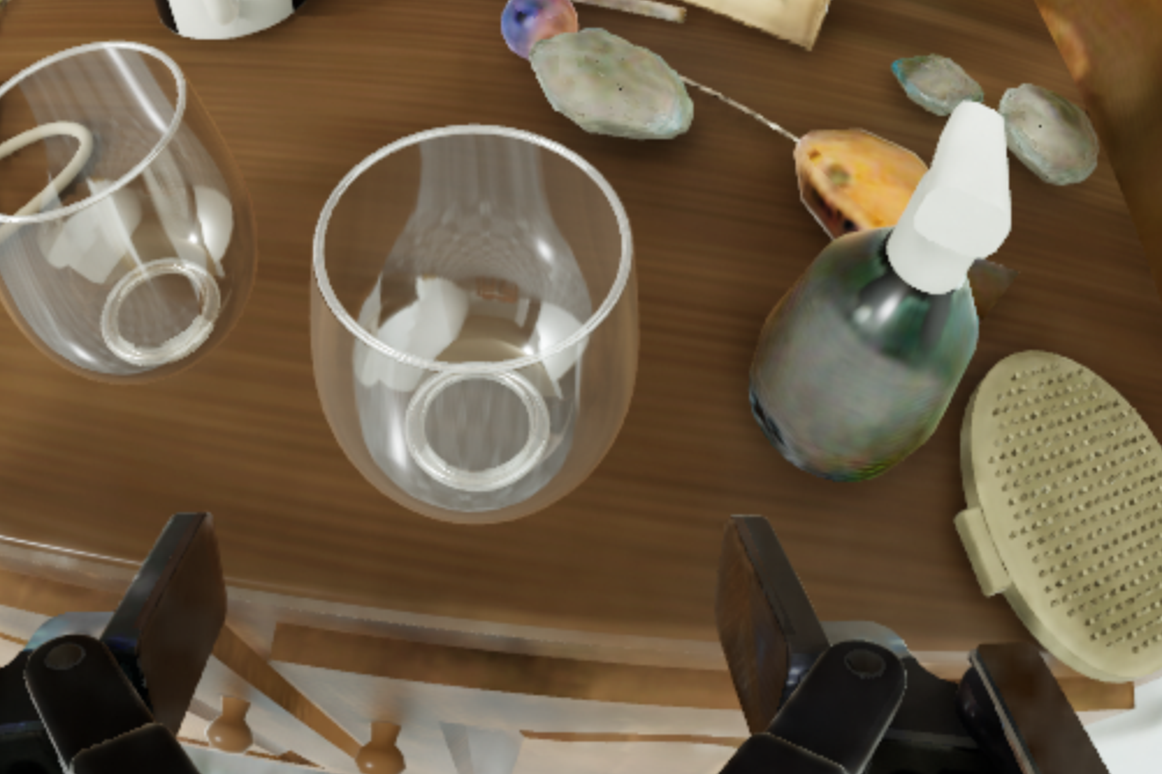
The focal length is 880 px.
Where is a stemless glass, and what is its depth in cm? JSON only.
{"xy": [506, 385], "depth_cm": 17.4}
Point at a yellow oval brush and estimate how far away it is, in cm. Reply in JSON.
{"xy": [1114, 510], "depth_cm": 23.6}
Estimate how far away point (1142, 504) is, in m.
0.239
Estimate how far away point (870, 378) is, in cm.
21.6
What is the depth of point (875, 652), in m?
0.099
